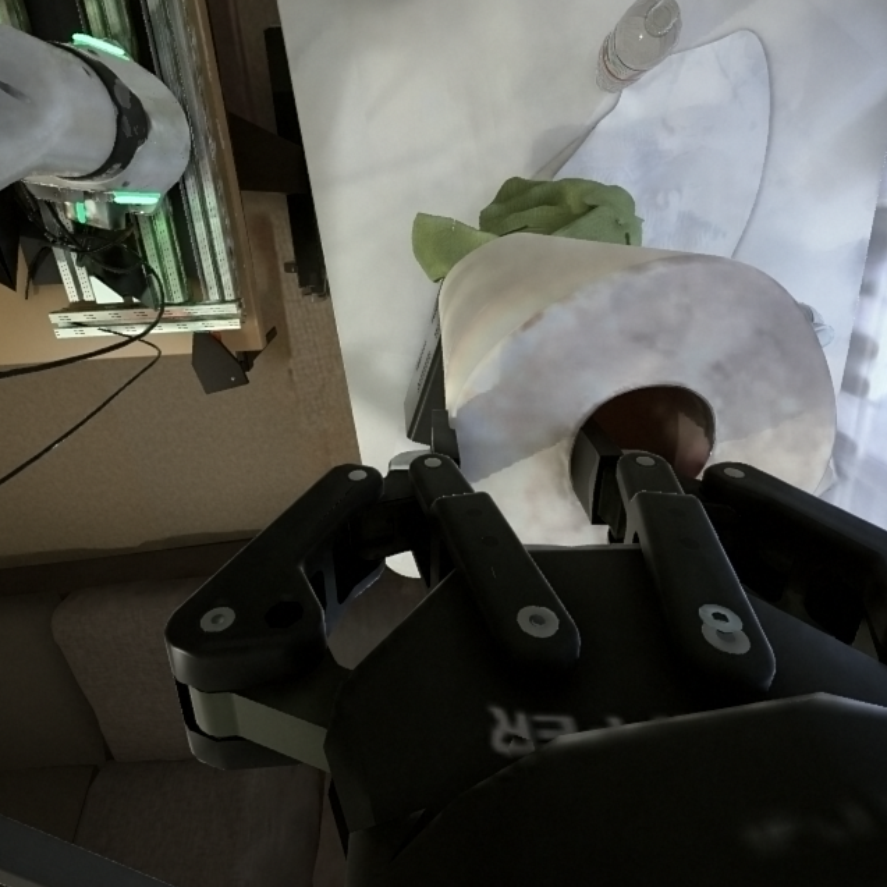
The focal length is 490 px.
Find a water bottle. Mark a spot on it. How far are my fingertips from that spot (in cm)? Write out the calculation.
Where the fingertips would meet: pixel (505, 434), depth ≈ 17.0 cm
Water bottle: pixel (653, 45), depth ≈ 49.4 cm
Ahead = object depth - fingertip depth = 49.4 - 17.0 = 32.4 cm
Right of the fingertips ≈ 20.7 cm
Down from the fingertips ≈ -36.6 cm
Distance = √(ahead² + right² + down²) = √(32.4² + 20.7² + (-36.6)²) = 53.1 cm
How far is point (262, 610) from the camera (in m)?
0.08
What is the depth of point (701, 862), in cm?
3.0
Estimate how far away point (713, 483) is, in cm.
11.5
